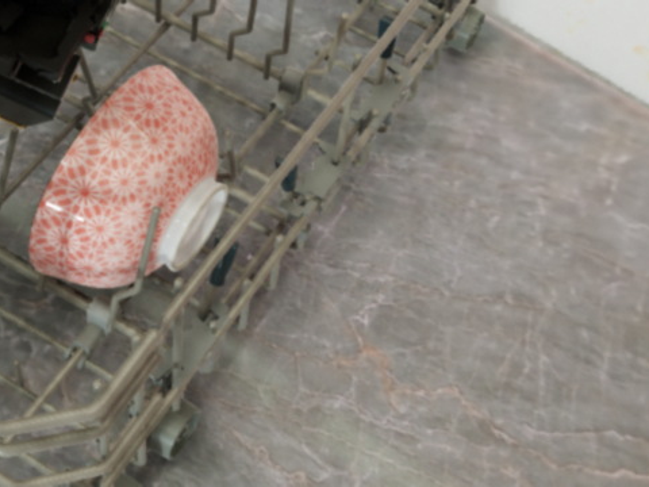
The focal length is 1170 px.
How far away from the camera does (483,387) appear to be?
2.075 ft

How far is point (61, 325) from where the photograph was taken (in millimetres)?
622

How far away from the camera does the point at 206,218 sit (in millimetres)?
584

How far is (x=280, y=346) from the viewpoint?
631 mm

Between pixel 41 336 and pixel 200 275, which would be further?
pixel 41 336

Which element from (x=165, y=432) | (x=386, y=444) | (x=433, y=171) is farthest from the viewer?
(x=433, y=171)

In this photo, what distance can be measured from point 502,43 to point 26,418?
0.459 meters

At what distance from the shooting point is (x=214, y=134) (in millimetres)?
570

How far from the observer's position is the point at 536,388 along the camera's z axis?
63.6 centimetres

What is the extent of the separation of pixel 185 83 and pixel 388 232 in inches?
6.25

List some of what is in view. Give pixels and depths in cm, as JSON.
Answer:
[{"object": "grey wire dish rack", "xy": [157, 428], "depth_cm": 56.4}, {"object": "bowl", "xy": [119, 142], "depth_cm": 52.2}]

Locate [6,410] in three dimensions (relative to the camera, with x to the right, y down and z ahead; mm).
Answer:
(-160, 84, 592)

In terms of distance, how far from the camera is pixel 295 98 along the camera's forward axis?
67.4 centimetres

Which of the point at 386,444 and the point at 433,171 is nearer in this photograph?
the point at 386,444

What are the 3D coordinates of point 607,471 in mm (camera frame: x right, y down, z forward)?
(149, 120, 615)

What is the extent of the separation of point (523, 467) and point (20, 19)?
340mm

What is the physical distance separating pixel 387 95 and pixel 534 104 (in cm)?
15.6

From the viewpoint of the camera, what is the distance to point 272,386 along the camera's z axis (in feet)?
2.027
